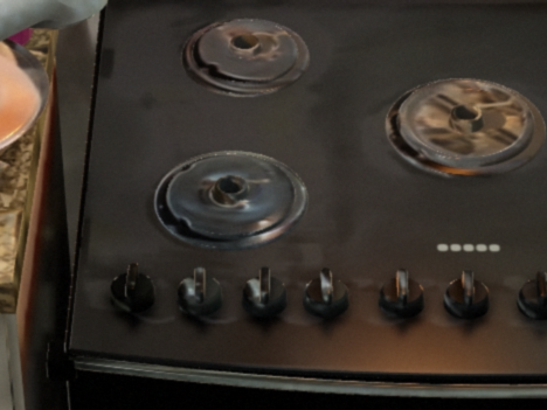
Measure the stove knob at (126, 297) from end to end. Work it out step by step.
Real size: about 4.4 cm
Edges: (115, 308), (148, 278)
Apparent size = sqrt((148 - 115)^2 + (308 - 278)^2) = 45 px
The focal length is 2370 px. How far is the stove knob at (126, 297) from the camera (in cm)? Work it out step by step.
Depth = focal length * real size / apparent size = 2370 * 4.4 / 45 = 231.7 cm
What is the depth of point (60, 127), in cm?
290.4
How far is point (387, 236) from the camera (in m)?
2.40
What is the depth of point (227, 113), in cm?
255.2
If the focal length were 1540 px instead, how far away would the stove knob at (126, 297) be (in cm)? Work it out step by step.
Depth = focal length * real size / apparent size = 1540 * 4.4 / 45 = 150.6 cm
